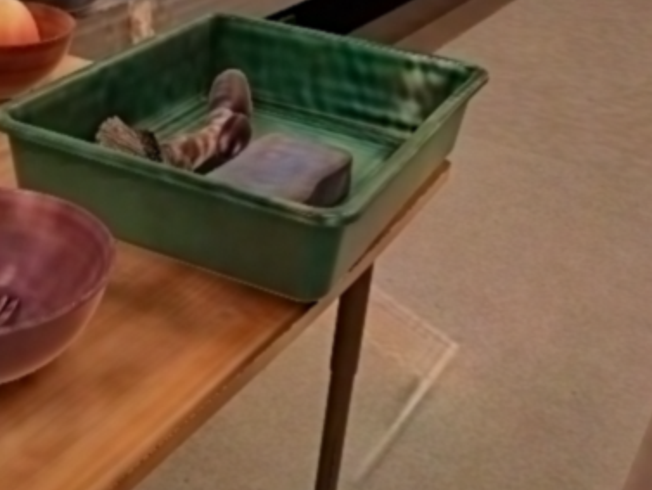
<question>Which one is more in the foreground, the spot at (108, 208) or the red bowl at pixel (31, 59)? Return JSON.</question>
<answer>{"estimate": "spot at (108, 208)"}</answer>
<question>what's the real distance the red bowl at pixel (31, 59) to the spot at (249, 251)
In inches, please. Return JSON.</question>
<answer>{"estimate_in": 13.3}</answer>
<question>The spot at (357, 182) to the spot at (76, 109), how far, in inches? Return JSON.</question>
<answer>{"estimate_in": 8.8}</answer>
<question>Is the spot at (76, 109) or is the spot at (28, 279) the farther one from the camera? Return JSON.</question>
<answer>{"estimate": "spot at (76, 109)"}</answer>
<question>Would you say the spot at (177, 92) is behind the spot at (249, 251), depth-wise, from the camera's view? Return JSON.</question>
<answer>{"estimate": true}</answer>
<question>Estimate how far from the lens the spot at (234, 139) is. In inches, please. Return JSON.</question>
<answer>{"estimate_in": 30.1}</answer>
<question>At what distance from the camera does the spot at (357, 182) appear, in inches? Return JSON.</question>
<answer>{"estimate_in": 30.8}</answer>
